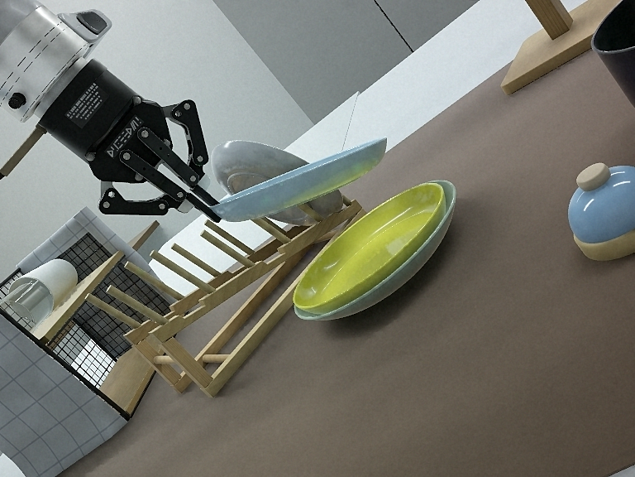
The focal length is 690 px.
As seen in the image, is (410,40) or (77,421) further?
(410,40)

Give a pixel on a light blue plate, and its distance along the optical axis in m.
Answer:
[335,168], 0.580 m

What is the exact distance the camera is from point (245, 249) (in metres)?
0.895

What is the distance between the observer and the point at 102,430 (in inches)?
34.43

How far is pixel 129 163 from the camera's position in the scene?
59.7 cm

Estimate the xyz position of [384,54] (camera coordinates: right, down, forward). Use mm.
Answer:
(237, -654, 2453)

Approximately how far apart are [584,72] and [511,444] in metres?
0.516

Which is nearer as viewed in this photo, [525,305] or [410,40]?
[525,305]

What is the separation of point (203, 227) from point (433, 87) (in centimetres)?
82.0

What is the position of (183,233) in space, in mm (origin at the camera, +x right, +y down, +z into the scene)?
(-396, -16, 2035)

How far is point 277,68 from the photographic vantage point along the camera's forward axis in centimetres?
252.3

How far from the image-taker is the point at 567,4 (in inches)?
41.18

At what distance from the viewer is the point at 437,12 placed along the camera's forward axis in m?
2.372

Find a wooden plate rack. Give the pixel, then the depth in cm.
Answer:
(226,288), 76.0 cm

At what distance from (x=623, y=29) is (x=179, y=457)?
1.798 feet

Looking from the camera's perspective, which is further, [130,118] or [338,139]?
[338,139]

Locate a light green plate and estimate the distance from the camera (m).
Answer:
(394,282), 0.589 m

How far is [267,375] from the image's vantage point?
681 millimetres

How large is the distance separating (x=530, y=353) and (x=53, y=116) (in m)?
0.410

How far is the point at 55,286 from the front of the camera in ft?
3.426
